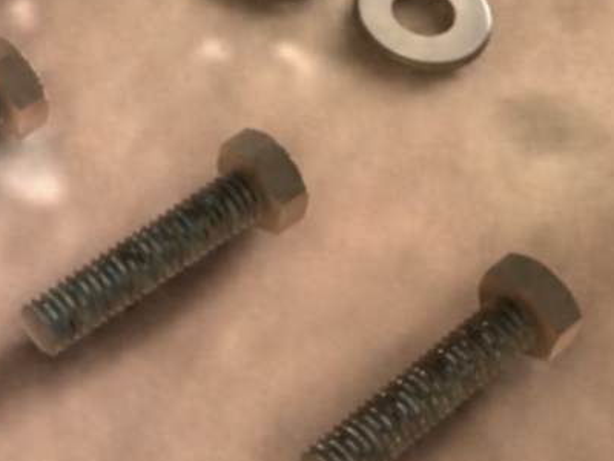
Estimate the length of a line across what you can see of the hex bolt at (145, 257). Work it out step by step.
Physical size ~ 4.8 cm
Edge pixels: (29, 336), (292, 160)
Size in pixels = sqrt((292 - 29)**2 + (336 - 160)**2) = 316 px
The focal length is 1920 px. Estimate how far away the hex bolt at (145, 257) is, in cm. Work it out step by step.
Depth = focal length * physical size / size in pixels = 1920 * 4.8 / 316 = 29.2 cm
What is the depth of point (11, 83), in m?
0.294
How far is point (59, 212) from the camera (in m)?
0.300
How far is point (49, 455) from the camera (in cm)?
27.6
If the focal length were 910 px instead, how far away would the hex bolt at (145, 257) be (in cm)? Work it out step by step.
Depth = focal length * physical size / size in pixels = 910 * 4.8 / 316 = 13.8 cm
